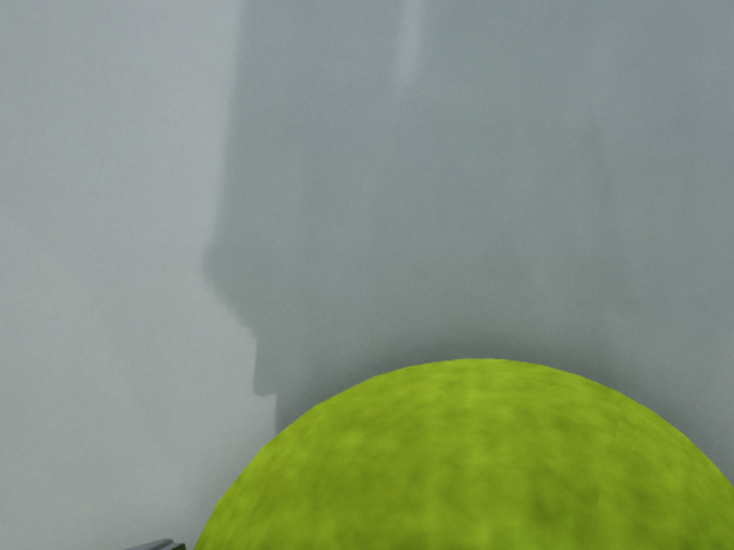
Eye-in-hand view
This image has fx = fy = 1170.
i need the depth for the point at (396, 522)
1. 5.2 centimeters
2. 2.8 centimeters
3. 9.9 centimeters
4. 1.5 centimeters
3. 9.9 centimeters
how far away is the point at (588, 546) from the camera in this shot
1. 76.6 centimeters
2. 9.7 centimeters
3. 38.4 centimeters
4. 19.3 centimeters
2. 9.7 centimeters
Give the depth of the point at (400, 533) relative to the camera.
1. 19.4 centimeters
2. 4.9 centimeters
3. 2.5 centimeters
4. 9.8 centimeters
4. 9.8 centimeters
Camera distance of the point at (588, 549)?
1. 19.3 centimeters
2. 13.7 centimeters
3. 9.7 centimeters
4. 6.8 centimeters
3. 9.7 centimeters
